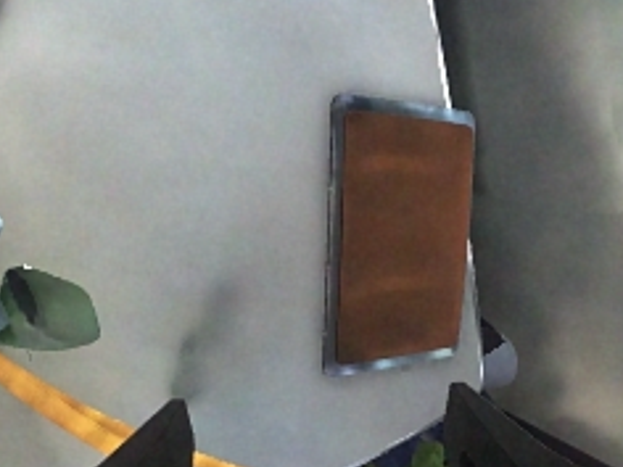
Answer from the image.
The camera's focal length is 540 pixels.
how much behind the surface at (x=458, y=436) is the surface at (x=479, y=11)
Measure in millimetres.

905

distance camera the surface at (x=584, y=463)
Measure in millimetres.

875

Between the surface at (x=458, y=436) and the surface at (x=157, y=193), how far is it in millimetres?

318

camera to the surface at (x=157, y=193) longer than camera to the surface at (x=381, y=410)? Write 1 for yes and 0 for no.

0

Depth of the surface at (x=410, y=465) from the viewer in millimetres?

757

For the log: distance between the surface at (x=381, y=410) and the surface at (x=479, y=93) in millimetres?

802

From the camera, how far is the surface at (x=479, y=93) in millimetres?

1084

